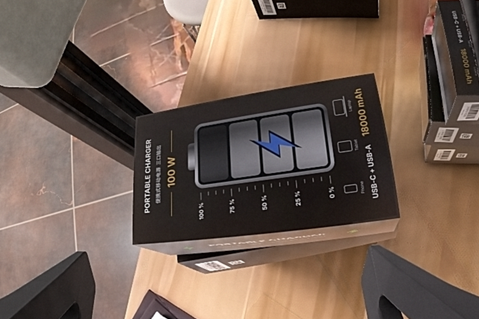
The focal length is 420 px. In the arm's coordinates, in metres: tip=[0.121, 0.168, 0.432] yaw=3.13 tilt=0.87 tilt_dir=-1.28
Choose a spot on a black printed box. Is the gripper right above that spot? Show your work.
Black printed box: pixel (264, 182)
Where the gripper would land: (335, 291)
Gap right in the image ~ -0.022 m
Gap up in the image ~ 0.068 m
Image right, in the arm's axes = (cos(yaw), sin(yaw)) = (cos(3.13), sin(3.13)) = (-1.000, 0.012)
Image up, in the arm's axes = (-sin(yaw), cos(yaw)) = (-0.012, -1.000)
Move = gap right * image right + gap up * image up = -0.022 * (-1.000, 0.012) + 0.068 * (-0.012, -1.000) = (0.021, -0.068) m
Goal = tip + move = (0.121, 0.168) + (0.021, -0.068) = (0.142, 0.100) m
Distance to move = sqrt(0.021**2 + (-0.068)**2) = 0.071 m
Lined up (within 0.02 m)? 0.071 >= 0.02, so no
